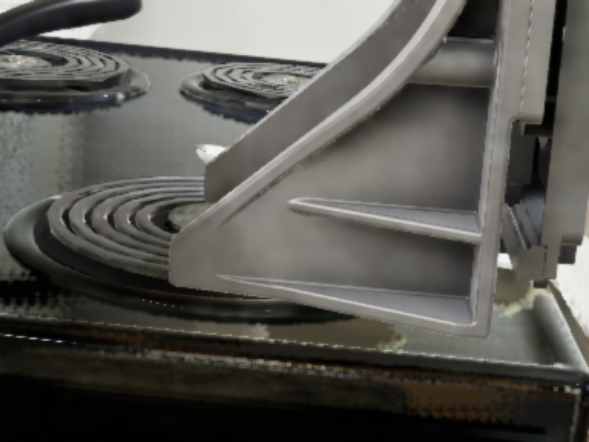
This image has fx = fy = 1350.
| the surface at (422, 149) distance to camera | 32.0 centimeters |
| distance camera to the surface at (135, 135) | 94.7 centimeters |
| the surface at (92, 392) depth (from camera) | 57.0 centimeters |
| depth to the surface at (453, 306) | 32.3 centimeters |
